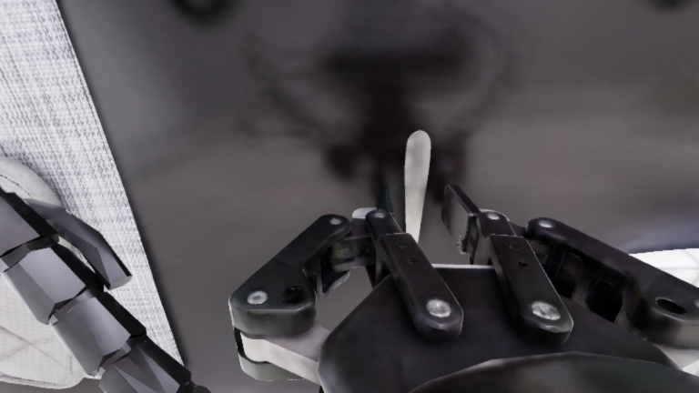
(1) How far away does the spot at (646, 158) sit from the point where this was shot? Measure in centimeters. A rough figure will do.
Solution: 17 centimeters
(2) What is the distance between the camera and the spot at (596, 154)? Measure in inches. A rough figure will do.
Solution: 7 inches
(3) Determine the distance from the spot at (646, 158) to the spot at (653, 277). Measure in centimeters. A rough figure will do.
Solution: 12 centimeters
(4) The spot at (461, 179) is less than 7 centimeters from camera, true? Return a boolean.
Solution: false
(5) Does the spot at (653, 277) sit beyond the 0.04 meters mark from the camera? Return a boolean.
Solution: true
